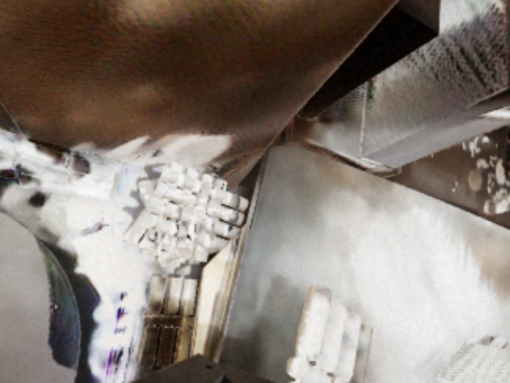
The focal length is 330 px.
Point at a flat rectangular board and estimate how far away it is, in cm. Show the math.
Position in the image: (212, 295)
Edges: (199, 285), (228, 292)
Size in pixels = sqrt((228 - 199)^2 + (292 - 285)^2) = 30 px
Real size: about 1.7 cm
Depth = focal length * real size / size in pixels = 330 * 1.7 / 30 = 18.7 cm
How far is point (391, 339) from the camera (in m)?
0.219
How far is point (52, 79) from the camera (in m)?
0.156
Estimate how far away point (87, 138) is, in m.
0.217
